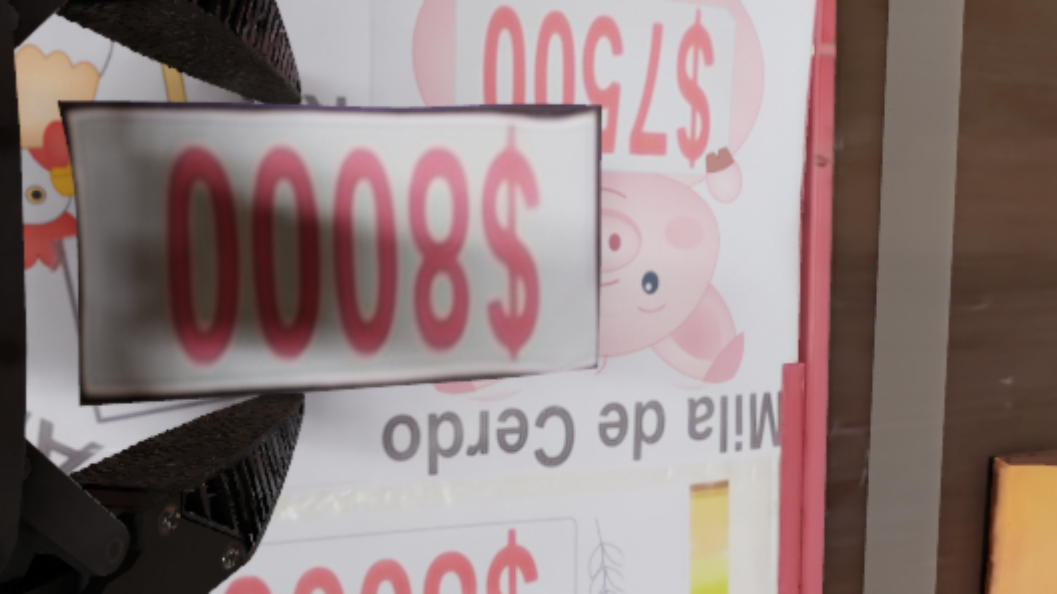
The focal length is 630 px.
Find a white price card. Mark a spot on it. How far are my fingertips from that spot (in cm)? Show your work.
Where the fingertips would meet: at (309, 249), depth: about 20.1 cm
White price card: at (205, 203), depth: about 18.3 cm
Ahead = object depth - fingertip depth = 18.3 - 20.1 = -1.8 cm
Right of the fingertips: about -2.4 cm
Down from the fingertips: about -1.2 cm
Total distance = sqrt(ahead^2 + right^2 + down^2) = sqrt((-1.8)^2 + (-2.4)^2 + (-1.2)^2) = 3.2 cm
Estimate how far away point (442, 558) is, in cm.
28.9
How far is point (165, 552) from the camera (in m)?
0.116
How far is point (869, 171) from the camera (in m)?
0.345
